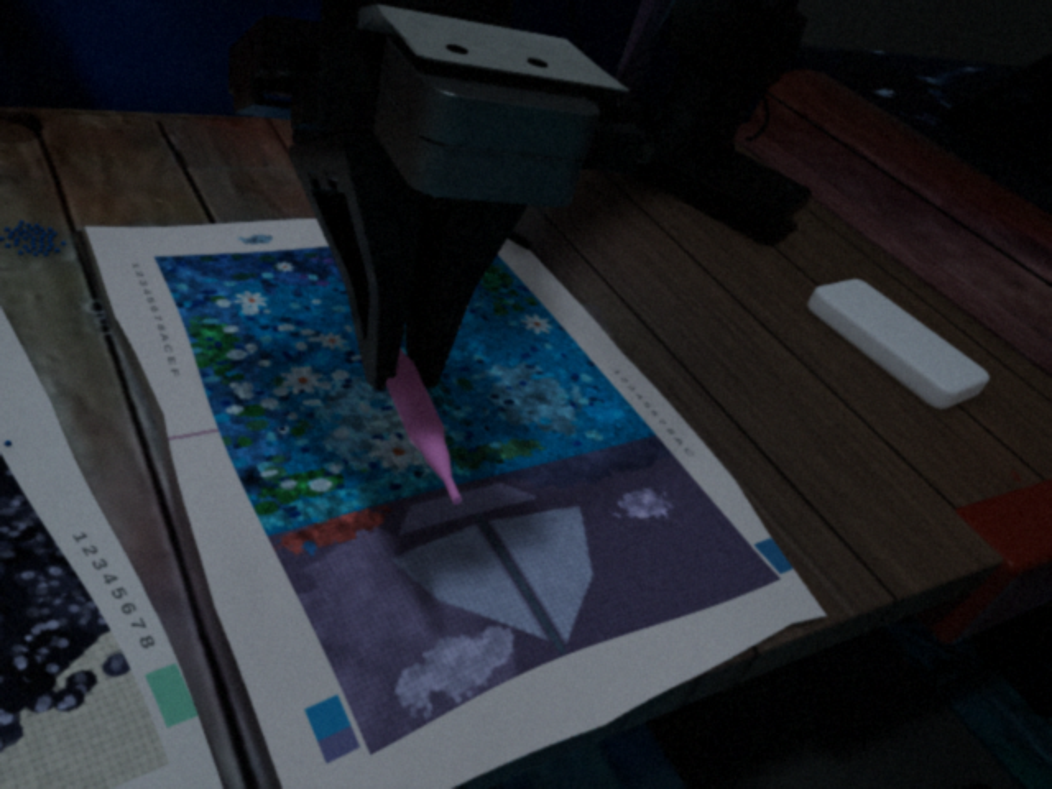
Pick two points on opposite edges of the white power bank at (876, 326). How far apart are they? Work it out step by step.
True size ≈ 11.9 cm
Endpoints: (822, 286), (970, 397)
Size in the image = √((970 − 822)² + (397 − 286)²) = 185 px
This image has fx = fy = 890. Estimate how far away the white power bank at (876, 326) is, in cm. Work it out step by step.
Distance = focal length × true size / size in the image = 890 × 11.9 / 185 = 57.2 cm
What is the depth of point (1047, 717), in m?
0.785
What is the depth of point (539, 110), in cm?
19.0
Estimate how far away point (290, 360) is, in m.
0.421
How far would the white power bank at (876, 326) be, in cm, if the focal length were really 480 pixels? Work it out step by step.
Distance = focal length × true size / size in the image = 480 × 11.9 / 185 = 30.9 cm
